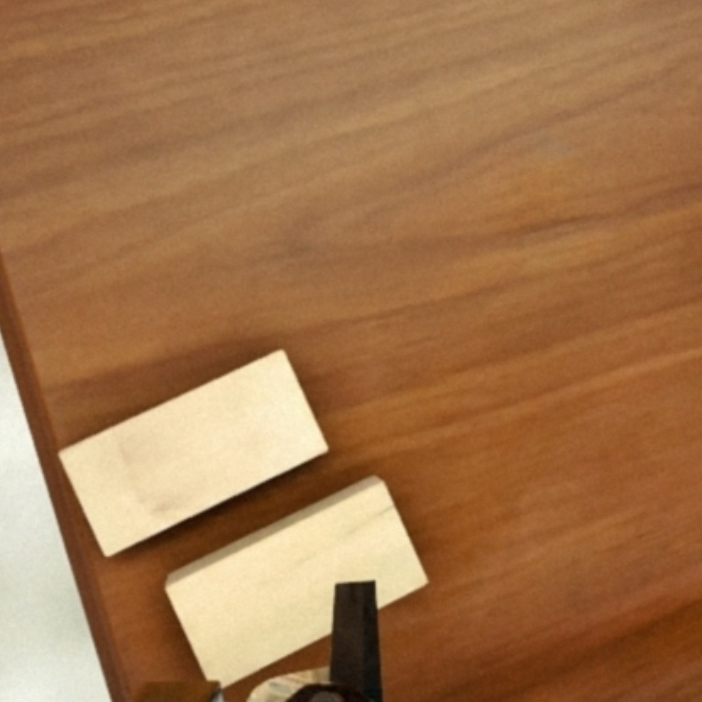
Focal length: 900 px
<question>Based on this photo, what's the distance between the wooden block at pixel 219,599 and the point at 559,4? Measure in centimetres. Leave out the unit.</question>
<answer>18.8</answer>
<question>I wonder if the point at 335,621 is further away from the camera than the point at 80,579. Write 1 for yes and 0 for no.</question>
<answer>0</answer>
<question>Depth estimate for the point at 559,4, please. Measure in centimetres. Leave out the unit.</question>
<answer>25.4</answer>
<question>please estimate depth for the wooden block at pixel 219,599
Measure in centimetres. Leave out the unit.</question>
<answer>22.3</answer>
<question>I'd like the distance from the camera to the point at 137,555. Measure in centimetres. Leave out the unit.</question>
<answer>23.5</answer>
